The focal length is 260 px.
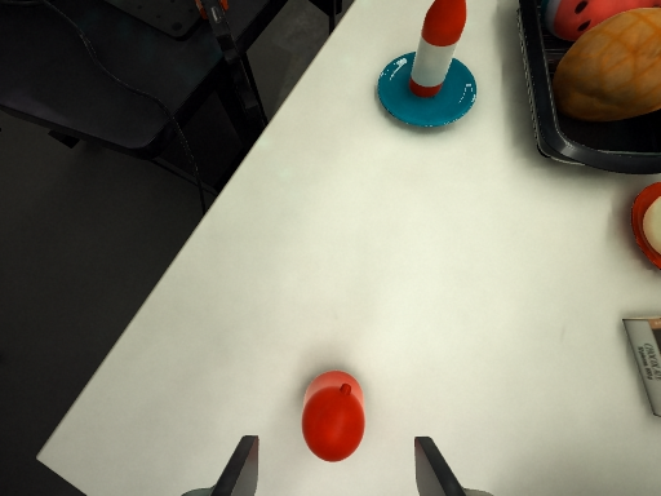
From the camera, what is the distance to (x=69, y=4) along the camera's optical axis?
30.3cm

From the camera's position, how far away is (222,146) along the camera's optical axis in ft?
2.952

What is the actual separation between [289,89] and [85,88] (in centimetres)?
109.1

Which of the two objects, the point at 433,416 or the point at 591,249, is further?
the point at 591,249

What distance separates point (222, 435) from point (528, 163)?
0.369 metres

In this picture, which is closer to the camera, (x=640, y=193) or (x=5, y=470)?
(x=640, y=193)

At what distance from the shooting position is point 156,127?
26.9 cm

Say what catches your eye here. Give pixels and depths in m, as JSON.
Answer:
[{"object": "teal round plate", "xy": [394, 101], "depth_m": 0.273}, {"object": "red sauce bottle", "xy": [434, 36], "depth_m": 0.218}]

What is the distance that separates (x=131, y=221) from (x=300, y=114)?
109.5cm

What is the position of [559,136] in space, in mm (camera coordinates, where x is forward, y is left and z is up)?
(233, -203, 99)

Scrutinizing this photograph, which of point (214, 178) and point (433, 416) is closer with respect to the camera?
point (433, 416)

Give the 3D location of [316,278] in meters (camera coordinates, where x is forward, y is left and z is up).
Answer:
(0.235, 0.012, -0.027)

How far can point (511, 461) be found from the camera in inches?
7.95

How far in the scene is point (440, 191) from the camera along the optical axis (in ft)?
0.837

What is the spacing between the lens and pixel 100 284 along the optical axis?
3.265 feet

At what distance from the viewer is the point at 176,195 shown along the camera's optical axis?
1.083 meters

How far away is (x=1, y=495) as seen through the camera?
83.6cm

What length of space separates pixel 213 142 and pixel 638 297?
3.385 feet
